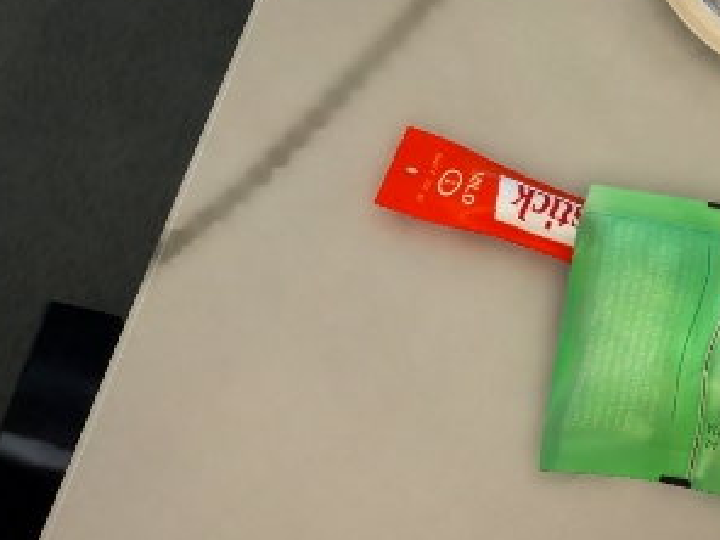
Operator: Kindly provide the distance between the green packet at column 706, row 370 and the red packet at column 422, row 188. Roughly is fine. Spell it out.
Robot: Twelve centimetres.
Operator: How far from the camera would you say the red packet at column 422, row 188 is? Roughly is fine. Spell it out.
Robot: Fifty-six centimetres.
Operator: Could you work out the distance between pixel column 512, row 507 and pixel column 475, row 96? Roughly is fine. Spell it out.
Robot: Fifteen centimetres.
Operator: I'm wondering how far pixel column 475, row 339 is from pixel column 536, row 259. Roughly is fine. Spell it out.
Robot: Four centimetres.
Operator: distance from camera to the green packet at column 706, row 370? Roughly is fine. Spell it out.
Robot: Fifty-one centimetres.
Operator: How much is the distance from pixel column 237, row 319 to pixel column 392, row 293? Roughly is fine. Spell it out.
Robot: Six centimetres.
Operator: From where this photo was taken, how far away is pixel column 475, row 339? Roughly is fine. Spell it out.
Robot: Fifty-four centimetres.
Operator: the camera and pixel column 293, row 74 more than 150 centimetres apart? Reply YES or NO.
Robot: NO.
